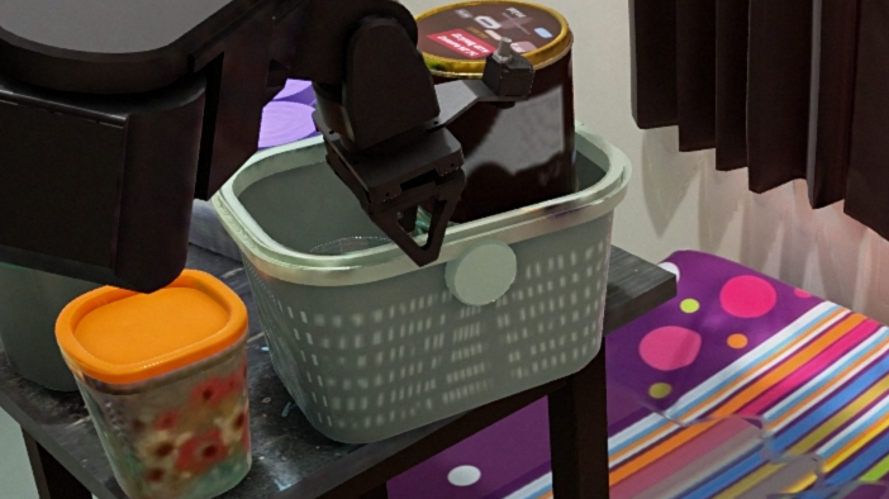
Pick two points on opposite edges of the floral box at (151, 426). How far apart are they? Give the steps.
Actual size: about 10.2 cm
Edges: (97, 433), (249, 414)
Apparent size = sqrt((249 - 97)^2 + (433 - 414)^2) = 153 px
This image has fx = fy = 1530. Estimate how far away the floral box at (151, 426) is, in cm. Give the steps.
Distance = focal length * actual size / apparent size = 1530 * 10.2 / 153 = 102.0 cm
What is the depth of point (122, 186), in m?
0.612
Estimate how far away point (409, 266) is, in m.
1.050
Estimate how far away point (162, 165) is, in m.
0.623
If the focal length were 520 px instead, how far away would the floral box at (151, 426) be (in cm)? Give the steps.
Distance = focal length * actual size / apparent size = 520 * 10.2 / 153 = 34.7 cm
